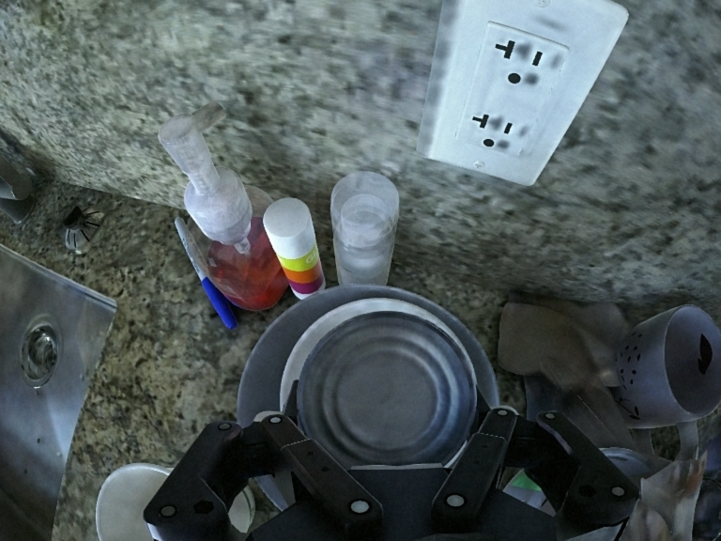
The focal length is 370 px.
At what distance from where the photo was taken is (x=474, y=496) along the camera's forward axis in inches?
3.22

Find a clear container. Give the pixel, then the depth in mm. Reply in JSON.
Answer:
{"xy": [363, 243], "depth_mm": 222}

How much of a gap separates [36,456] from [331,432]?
0.609 metres

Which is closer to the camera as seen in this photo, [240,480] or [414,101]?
[240,480]

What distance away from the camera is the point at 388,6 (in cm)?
12.2

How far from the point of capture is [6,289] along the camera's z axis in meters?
0.494

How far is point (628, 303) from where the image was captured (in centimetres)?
26.9

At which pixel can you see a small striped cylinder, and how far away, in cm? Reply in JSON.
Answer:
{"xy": [307, 280], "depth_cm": 27.9}

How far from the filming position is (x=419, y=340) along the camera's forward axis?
159mm

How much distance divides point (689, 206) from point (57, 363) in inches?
29.89

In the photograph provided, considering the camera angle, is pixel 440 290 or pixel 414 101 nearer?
pixel 414 101

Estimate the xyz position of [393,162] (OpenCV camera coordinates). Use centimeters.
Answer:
(1.9, -6.3, 21.1)

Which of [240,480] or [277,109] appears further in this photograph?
[277,109]

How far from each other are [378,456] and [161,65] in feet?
0.776

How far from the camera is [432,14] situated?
12.0 centimetres

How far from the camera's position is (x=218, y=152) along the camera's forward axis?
0.248 metres

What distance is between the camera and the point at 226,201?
20.4cm

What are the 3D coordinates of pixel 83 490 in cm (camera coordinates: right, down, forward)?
(-26.2, 20.8, 23.9)

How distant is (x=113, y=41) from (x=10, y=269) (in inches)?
26.13
